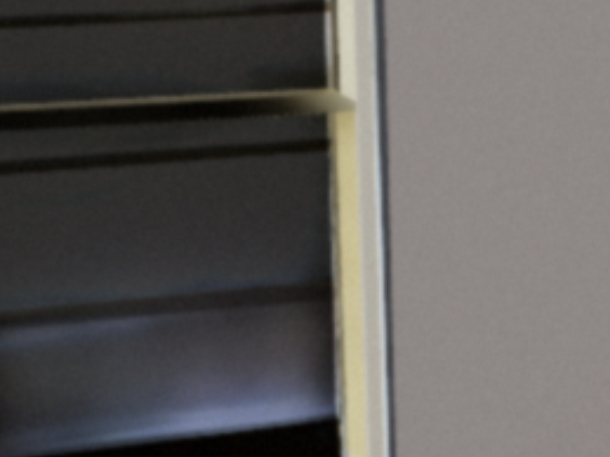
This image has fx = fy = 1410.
Is the spot at pixel (352, 281) nearer than 4 m to the camera or not? Answer yes or no.
Yes.

What's the range from the camera to the spot at pixel (347, 199), in meters? Round it.
Roughly 2.2 m.

Give the depth of the spot at pixel (330, 159) relative to the camera. Report lengths in meters. Round it.
Roughly 2.2 m.

Depth estimate for the spot at pixel (352, 201), please. Report lengths in meters. Round it.
Roughly 2.2 m.

i need the depth for the spot at pixel (354, 64)
Report lengths in meters. Round it.
Roughly 2.1 m.

is the spot at pixel (340, 102) further away than 3 m from cam
Answer yes or no.
No.

What's the camera depth reading for the spot at pixel (154, 100), in meters? Round it.
Roughly 2.1 m.

